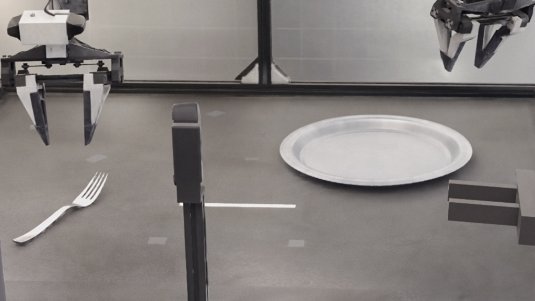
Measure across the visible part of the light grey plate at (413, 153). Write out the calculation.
Physical size ≈ 26.1 cm
Opposite edges: (280, 151), (472, 151)
Size in the image = 472 − 280 = 192 px
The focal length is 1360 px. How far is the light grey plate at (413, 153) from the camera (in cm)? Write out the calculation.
Distance from the camera = focal length × physical size ÷ size in the image = 1360 × 26.1 ÷ 192 = 184.9 cm
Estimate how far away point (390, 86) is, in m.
2.090
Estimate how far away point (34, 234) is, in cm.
165.9
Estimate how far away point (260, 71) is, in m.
2.101
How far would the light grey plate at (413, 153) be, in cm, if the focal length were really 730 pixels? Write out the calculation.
Distance from the camera = focal length × physical size ÷ size in the image = 730 × 26.1 ÷ 192 = 99.2 cm
